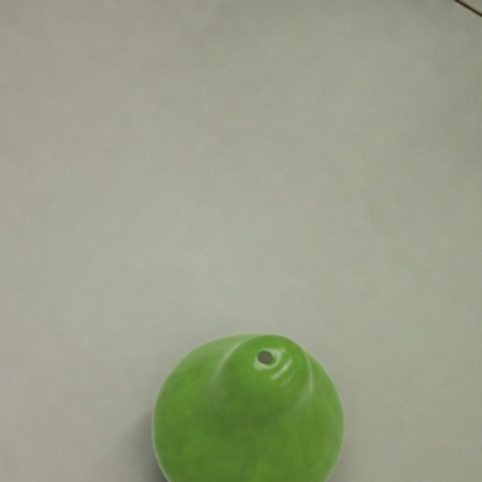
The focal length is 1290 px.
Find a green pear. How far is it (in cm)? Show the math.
Location: (283, 407)
Edge pixels: (152, 427), (344, 427)
Apparent size = 344 - 152 = 192 px
Actual size ≈ 7.5 cm
Depth = focal length * actual size / apparent size = 1290 * 7.5 / 192 = 50.4 cm
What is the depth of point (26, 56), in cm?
66.6
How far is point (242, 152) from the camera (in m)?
0.63
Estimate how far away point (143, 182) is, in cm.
62.1
